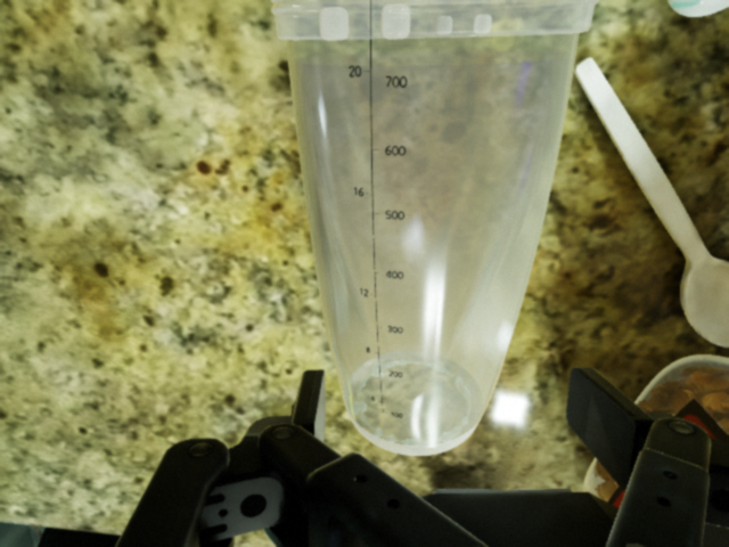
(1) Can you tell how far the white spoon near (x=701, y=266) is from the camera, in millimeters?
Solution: 221
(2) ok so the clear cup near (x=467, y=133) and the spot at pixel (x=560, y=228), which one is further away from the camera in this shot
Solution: spot at pixel (x=560, y=228)
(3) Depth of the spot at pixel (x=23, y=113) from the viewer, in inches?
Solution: 8.4
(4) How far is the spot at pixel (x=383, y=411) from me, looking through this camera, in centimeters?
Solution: 17.9
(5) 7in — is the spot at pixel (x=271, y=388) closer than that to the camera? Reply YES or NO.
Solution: NO
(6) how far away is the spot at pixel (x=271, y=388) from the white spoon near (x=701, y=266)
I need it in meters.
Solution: 0.244
